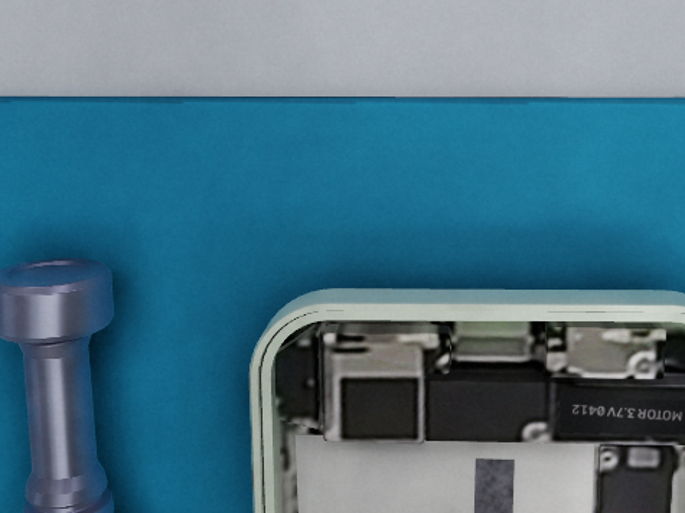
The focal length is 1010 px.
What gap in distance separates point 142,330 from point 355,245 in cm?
3.7

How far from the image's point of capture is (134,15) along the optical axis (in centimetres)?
15.6

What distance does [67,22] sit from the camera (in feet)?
0.515

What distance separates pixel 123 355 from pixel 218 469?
0.024 m

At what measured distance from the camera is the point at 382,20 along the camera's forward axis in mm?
151

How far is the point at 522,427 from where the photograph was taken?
146mm

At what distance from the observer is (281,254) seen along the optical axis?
16.1cm

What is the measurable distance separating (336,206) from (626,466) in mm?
59

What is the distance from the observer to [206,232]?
16.1 cm

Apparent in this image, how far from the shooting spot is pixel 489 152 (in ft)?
0.503

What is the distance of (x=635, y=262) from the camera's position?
155 mm

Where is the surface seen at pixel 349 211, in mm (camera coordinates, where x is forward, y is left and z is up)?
(158, -1, 7)

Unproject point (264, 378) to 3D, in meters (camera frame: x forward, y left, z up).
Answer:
(0.147, 0.011, -0.017)
